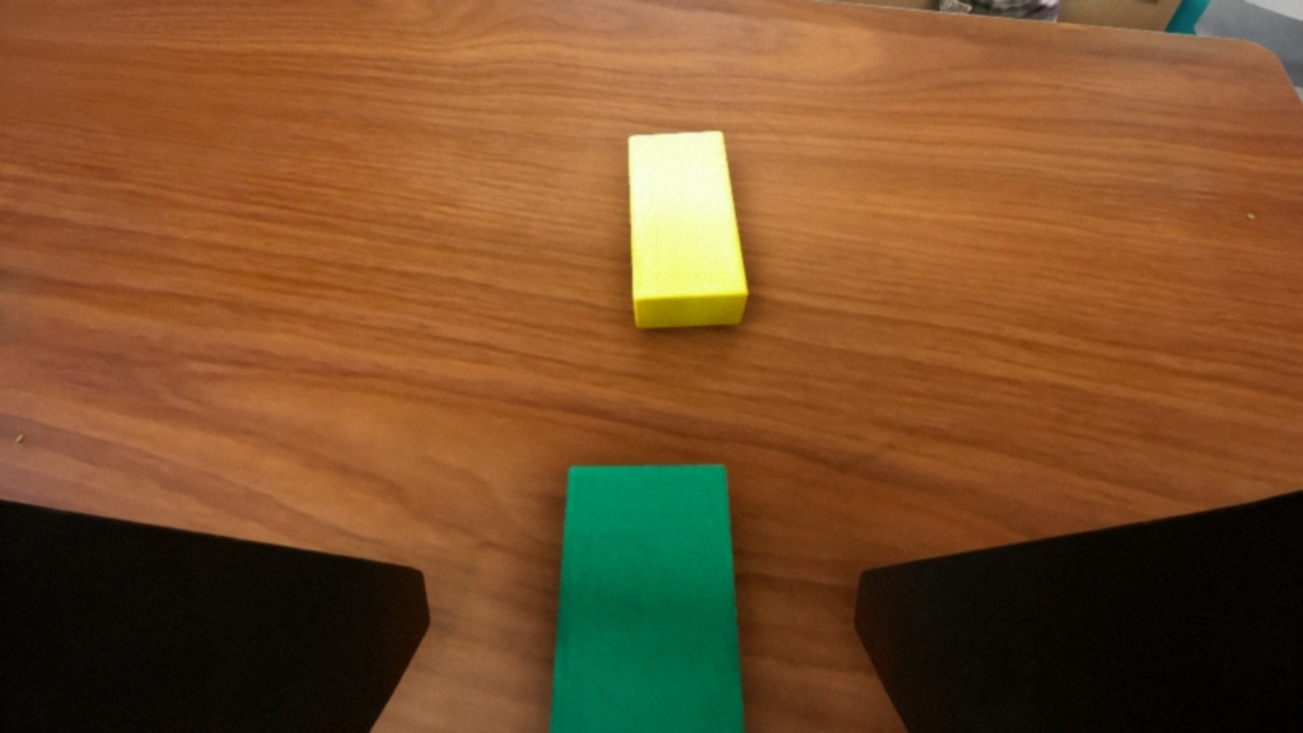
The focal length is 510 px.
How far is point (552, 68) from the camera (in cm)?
19.3
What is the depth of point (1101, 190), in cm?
15.8
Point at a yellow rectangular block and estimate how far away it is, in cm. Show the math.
Location: (682, 244)
Endpoints: (631, 232), (736, 227)
Size in the image = √((736 - 631)² + (232 - 227)²) = 105 px
True size ≈ 2.8 cm
Depth = focal length · true size / size in the image = 510 · 2.8 / 105 = 13.6 cm
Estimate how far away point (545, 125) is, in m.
0.179
